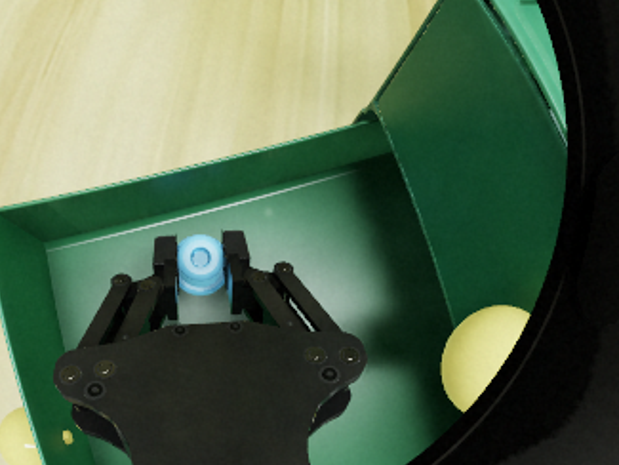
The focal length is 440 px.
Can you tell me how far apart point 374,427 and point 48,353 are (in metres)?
0.158

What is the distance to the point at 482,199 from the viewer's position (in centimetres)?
12.0

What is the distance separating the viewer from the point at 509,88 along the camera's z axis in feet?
0.315

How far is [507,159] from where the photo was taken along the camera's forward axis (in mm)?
106

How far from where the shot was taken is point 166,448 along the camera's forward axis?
3.75 inches

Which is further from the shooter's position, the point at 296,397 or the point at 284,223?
the point at 284,223

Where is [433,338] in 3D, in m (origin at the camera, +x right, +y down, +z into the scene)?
(0.067, 0.057, 0.227)

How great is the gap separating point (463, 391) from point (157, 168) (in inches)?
9.99

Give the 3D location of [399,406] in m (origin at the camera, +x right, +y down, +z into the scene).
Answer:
(0.049, 0.090, 0.215)

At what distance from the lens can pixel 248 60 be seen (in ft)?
1.071

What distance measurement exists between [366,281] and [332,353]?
0.100 meters

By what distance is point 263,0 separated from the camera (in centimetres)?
34.3

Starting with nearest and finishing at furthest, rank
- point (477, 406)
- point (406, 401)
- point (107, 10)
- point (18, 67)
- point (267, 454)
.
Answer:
1. point (477, 406)
2. point (267, 454)
3. point (406, 401)
4. point (18, 67)
5. point (107, 10)

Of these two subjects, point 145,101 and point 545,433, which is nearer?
point 545,433

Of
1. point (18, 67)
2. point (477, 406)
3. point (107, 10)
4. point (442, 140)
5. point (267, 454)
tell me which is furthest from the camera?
point (107, 10)

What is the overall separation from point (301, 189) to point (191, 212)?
58mm

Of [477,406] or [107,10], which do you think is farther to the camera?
[107,10]

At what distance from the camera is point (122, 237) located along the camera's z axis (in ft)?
0.653

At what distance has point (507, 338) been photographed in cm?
10.0

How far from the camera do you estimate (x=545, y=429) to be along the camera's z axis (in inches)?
0.65

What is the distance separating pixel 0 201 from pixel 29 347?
183 mm

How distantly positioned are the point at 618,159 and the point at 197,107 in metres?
0.322

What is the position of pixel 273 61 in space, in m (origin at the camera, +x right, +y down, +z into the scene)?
(-0.026, -0.136, 0.331)
